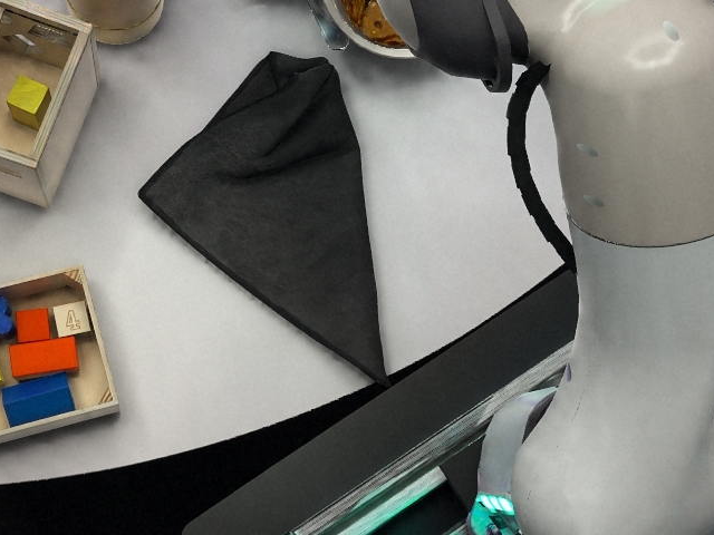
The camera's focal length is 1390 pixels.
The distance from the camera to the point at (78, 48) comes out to 3.9 feet.
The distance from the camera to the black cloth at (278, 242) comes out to 4.3 feet.
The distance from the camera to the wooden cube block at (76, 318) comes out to 4.1 feet.
